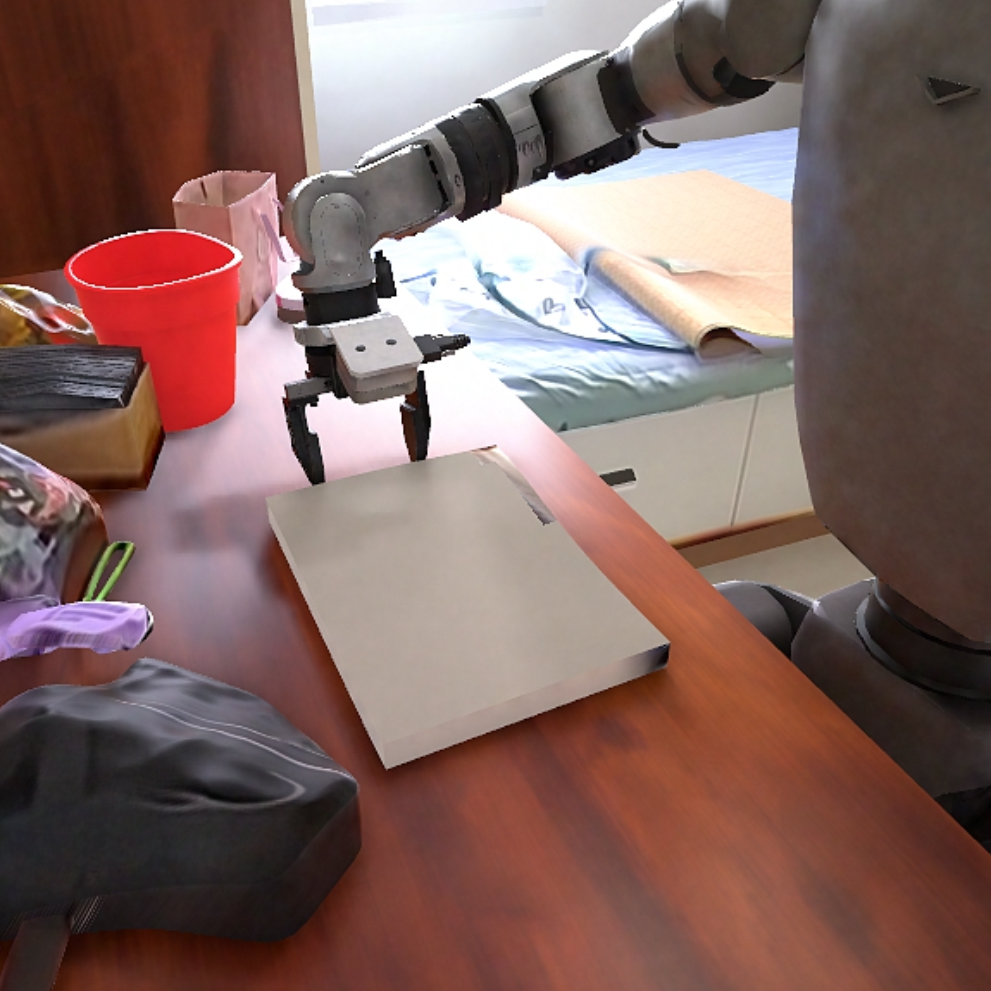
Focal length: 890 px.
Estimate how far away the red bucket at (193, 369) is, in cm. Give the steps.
Real size ≈ 11.2 cm
Opposite edges: (93, 330), (236, 330)
Apparent size = 236 - 93 = 143 px
Distance = focal length · real size / apparent size = 890 · 11.2 / 143 = 69.7 cm
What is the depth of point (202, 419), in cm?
74.1
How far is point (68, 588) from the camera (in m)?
0.53
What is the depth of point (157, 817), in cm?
36.8
